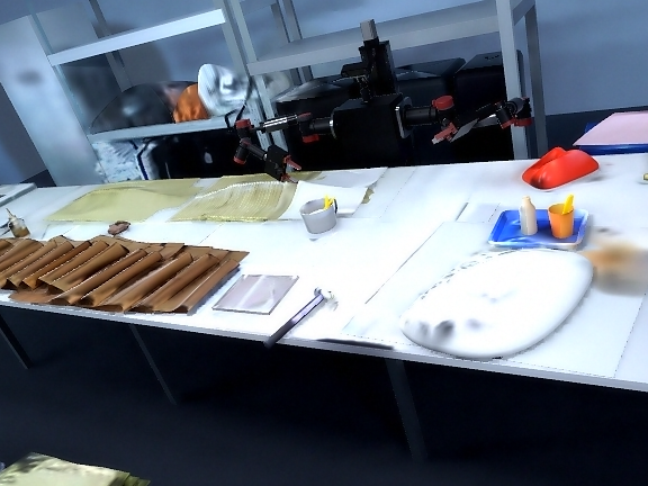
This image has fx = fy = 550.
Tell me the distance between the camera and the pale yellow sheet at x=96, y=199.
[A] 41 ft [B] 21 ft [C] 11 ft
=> [C]
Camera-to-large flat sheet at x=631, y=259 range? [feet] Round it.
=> 5 ft
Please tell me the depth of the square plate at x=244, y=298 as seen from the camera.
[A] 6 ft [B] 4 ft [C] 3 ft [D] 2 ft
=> [A]
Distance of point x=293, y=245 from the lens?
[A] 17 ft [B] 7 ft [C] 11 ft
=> [B]
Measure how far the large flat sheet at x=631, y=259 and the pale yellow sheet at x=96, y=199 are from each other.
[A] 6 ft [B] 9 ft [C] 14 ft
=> [B]
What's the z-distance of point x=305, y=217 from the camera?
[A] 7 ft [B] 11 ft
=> [A]
